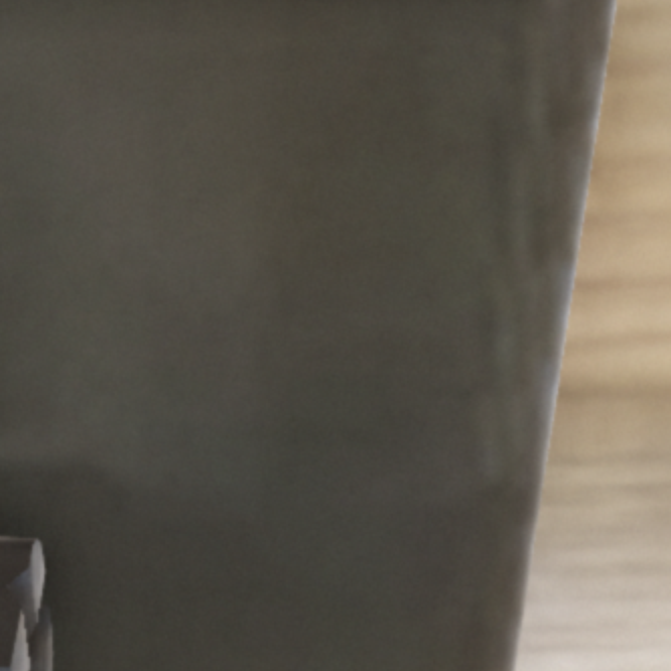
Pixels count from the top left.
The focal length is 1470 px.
How much distance separates the camera from the surface at [97, 551]? Report lengths in centimeters. Reply in plain English.
Roughly 14.2 cm.

For this image, determine the depth of the surface at [549, 393]. Report lengths in centimeters. Reply in plain English.
The surface at [549, 393] sits about 14.1 cm away.

Check: the surface at [319, 71] nearer than 7 cm to camera? Reply YES or NO.
NO

Is the surface at [248, 136] farther from the camera than the surface at [611, 663], or is it the other way around? Reply in plain English.
The surface at [611, 663], it's more distant.

What's the length of the vector from the surface at [549, 393] to the surface at [611, 663]? Report lengths in centimeters. Reply in plain English.
approx 7.6 cm

What's the camera's distance to the surface at [375, 224]? Report lengths in centimeters. Reply in plain English.
Approximately 12.4 cm.

How far is the surface at [41, 138] from where the picture was taken? Report lengths in centimeters. Reply in plain English.
About 11.8 cm.

Please compute the straight-line distance between the surface at [319, 71] and the surface at [97, 551]. Report lengths in centimeters. Reply in plain English.
Roughly 5.4 cm in a straight line.

